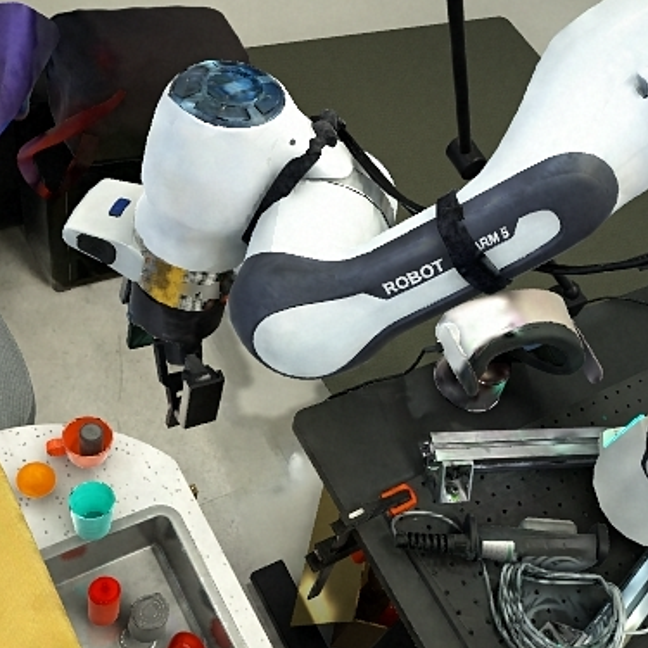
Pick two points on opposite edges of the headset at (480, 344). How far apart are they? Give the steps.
Physical size ≈ 20.3 cm
Opposite edges: (425, 351), (582, 333)
Apparent size = √((582 - 425)² + (351 - 333)²) = 158 px
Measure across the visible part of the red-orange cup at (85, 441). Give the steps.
Physical size ≈ 6.1 cm
Opposite edges: (62, 432), (108, 450)
Apparent size = √((108 - 62)² + (450 - 432)²) = 49 px
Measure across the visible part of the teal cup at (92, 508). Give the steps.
Physical size ≈ 7.2 cm
Opposite edges: (92, 480), (92, 540)
Apparent size = 540 - 480 = 60 px
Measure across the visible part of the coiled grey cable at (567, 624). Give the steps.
Physical size ≈ 14.6 cm
Opposite edges: (496, 612), (625, 634)
Apparent size = √((625 - 496)² + (634 - 612)²) = 131 px
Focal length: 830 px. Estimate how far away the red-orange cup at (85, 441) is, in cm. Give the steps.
Distance from the camera = focal length × physical size / apparent size = 830 × 6.1 / 49 = 103.3 cm
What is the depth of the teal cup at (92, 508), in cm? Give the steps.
Distance from the camera = focal length × physical size / apparent size = 830 × 7.2 / 60 = 99.6 cm
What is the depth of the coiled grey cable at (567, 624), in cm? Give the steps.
Distance from the camera = focal length × physical size / apparent size = 830 × 14.6 / 131 = 92.5 cm
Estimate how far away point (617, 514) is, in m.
0.994
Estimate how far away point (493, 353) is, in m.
0.955
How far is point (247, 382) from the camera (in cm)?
180.6
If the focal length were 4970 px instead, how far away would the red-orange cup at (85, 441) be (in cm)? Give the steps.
Distance from the camera = focal length × physical size / apparent size = 4970 × 6.1 / 49 = 618.7 cm
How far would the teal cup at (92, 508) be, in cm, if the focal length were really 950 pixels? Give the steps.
Distance from the camera = focal length × physical size / apparent size = 950 × 7.2 / 60 = 114.0 cm
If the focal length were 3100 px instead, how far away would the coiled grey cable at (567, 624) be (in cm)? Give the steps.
Distance from the camera = focal length × physical size / apparent size = 3100 × 14.6 / 131 = 345.5 cm
